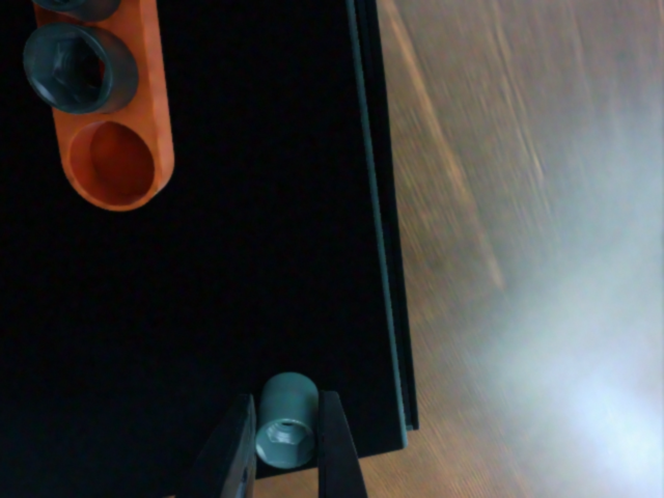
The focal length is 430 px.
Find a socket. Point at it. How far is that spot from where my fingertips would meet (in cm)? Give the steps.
Where the fingertips would meet: at (287, 411), depth ≈ 10.8 cm
Socket: at (65, 52), depth ≈ 7.2 cm
Forward = object depth − fingertip depth = 7.2 − 10.8 = -3.6 cm
Right of the fingertips ≈ -3.3 cm
Down from the fingertips ≈ -7.4 cm
Total distance = √(forward² + right² + down²) = √((-3.6)² + (-3.3)² + (-7.4)²) = 8.9 cm
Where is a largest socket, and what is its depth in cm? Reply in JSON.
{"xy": [282, 435], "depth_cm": 11.3}
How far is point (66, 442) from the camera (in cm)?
13.1
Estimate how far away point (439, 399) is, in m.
0.250
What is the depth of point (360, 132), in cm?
10.4
